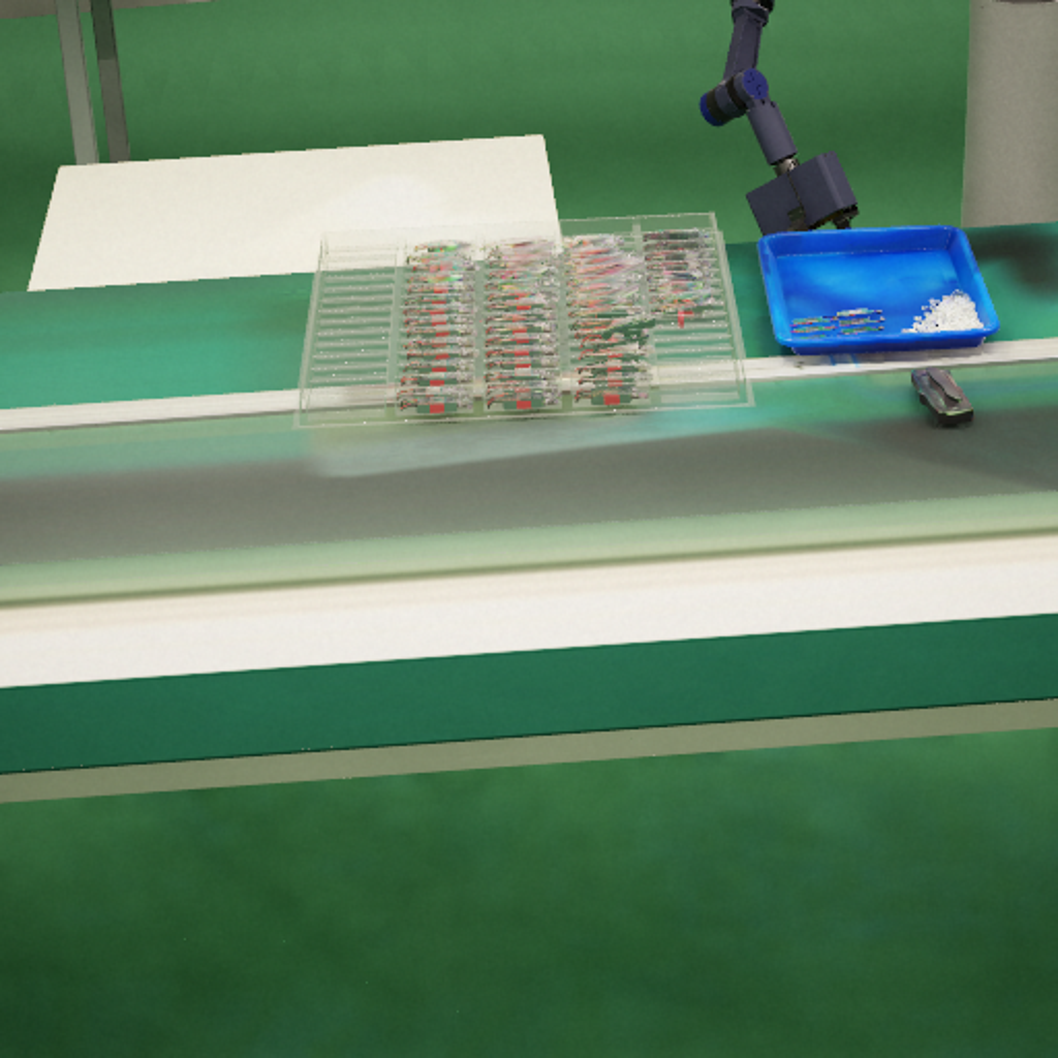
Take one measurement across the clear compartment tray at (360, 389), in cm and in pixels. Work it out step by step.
True span ≈ 50.2 cm
Edges: (306, 330), (737, 309)
Apparent span = sqrt((737 - 306)^2 + (330 - 309)^2) = 432 px
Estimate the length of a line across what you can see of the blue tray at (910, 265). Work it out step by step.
True span ≈ 25.3 cm
Edges: (766, 295), (985, 284)
Apparent span = sqrt((985 - 766)^2 + (295 - 284)^2) = 219 px
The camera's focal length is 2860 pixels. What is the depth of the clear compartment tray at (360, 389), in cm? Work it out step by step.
Depth = focal length * true span / apparent span = 2860 * 50.2 / 432 = 332.3 cm
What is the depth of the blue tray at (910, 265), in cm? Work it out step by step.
Depth = focal length * true span / apparent span = 2860 * 25.3 / 219 = 330.4 cm
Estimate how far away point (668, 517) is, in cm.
291.6
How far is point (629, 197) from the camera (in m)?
5.749
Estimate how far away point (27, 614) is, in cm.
278.9
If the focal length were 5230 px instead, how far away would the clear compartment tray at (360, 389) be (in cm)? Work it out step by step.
Depth = focal length * true span / apparent span = 5230 * 50.2 / 432 = 607.7 cm
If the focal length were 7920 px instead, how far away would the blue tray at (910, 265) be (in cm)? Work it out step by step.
Depth = focal length * true span / apparent span = 7920 * 25.3 / 219 = 915.0 cm
